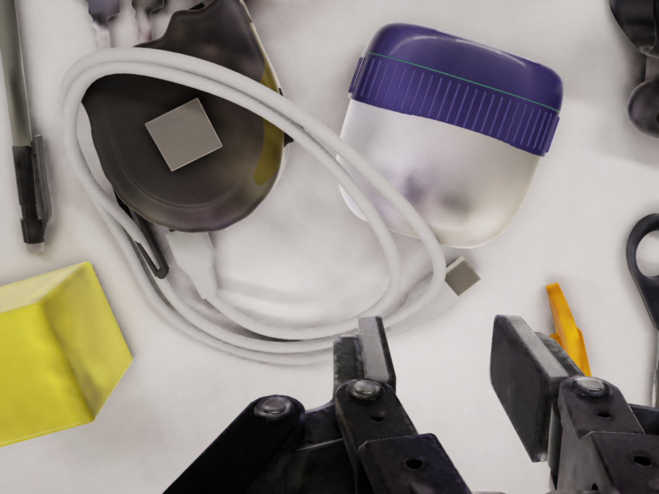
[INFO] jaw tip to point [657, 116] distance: 12.6 cm
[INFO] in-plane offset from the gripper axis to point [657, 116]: right: 9.0 cm / up: 5.9 cm
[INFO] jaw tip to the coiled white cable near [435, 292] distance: 5.6 cm
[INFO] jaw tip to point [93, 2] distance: 17.4 cm
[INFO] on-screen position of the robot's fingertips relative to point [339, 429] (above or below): above
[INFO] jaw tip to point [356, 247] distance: 9.0 cm
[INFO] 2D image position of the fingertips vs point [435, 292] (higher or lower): lower
